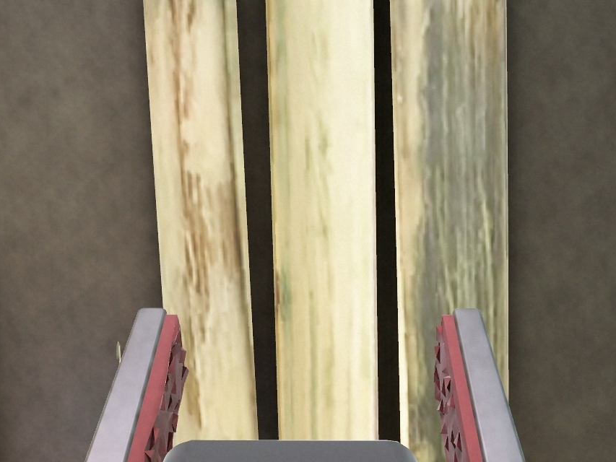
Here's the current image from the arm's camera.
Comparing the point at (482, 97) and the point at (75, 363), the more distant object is the point at (75, 363).
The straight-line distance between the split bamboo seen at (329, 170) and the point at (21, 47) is 12.2 cm.
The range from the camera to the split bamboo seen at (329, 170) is 26.6 cm.
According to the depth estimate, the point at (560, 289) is 29.6 cm from the camera.
